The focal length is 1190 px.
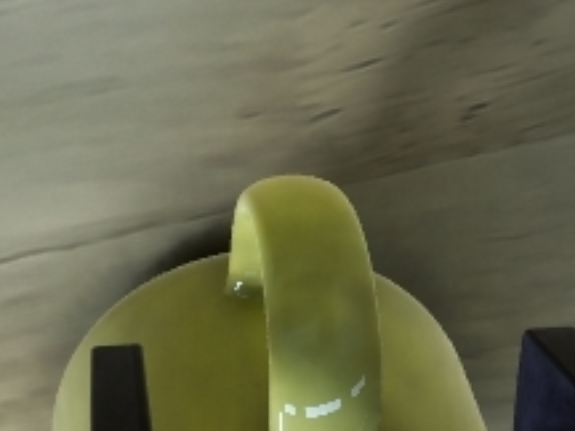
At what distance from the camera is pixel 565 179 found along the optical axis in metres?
0.243

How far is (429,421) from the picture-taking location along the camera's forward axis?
20.3cm

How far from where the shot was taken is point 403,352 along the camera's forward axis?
217 millimetres

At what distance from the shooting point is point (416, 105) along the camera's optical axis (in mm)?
229

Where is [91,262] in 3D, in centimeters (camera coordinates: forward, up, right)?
(23.8, -0.9, -3.9)

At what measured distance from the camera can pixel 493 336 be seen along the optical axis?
0.264 m

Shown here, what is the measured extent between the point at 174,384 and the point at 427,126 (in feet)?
0.227

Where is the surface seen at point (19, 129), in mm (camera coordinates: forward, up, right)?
(219, 16, -49)

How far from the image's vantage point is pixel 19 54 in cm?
21.0

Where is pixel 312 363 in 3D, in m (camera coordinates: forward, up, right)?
(0.166, -0.020, 0.003)

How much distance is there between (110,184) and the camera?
0.749 ft

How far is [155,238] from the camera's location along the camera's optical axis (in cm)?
23.7

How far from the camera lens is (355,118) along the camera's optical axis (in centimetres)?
22.8
